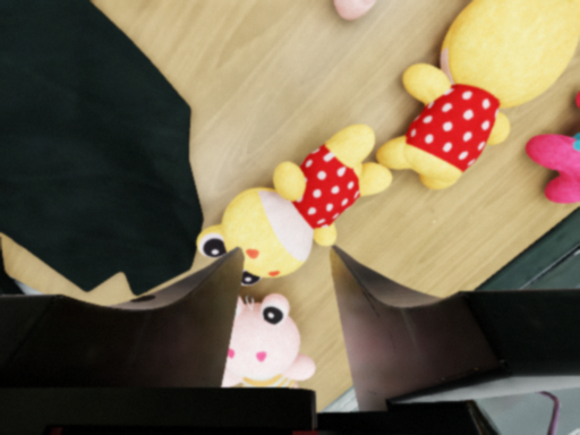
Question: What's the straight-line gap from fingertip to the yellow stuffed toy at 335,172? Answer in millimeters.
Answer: 119mm.

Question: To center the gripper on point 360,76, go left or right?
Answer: Right.

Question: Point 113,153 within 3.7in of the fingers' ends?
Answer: No.

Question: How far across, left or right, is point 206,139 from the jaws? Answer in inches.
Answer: 3.5in to the left.

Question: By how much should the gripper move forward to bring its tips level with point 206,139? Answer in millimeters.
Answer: 160mm.

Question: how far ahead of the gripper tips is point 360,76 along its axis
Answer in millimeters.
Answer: 205mm.

